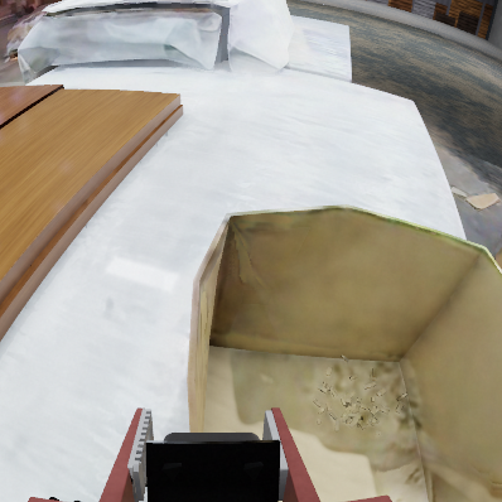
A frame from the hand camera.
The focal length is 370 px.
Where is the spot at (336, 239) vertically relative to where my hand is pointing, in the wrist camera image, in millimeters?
up by 71 millimetres

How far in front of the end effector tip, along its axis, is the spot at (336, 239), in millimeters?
~132 millimetres

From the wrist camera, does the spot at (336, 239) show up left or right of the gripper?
right

